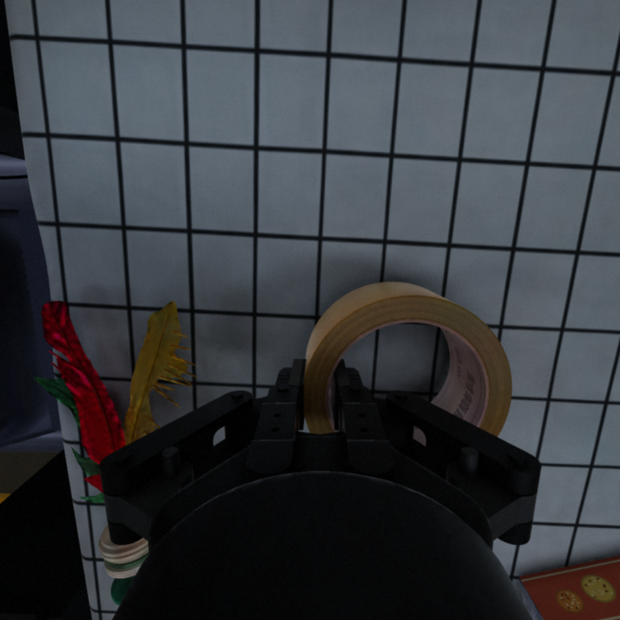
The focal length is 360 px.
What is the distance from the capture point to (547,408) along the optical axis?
23.1 centimetres

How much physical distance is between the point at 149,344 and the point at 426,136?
0.189 meters

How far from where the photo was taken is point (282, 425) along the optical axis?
0.373ft

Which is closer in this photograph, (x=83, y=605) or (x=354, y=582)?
(x=354, y=582)

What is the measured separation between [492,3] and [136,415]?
0.951 ft

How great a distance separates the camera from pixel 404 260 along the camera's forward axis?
0.697 ft

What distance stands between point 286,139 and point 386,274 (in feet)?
0.314

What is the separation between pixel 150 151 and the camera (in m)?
0.202

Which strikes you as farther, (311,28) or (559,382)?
(559,382)

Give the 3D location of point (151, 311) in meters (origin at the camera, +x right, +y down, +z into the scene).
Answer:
(-0.097, 0.001, 0.222)

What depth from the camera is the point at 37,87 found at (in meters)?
0.197

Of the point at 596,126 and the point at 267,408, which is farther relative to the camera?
the point at 596,126

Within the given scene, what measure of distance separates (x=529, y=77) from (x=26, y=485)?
0.593m

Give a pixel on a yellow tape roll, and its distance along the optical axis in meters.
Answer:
(368, 309), 0.158 meters

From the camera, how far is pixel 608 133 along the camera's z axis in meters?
0.196

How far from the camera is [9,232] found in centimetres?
36.3

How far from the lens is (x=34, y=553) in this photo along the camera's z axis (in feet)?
1.082

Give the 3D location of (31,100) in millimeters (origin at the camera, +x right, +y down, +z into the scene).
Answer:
(-151, -114, 198)
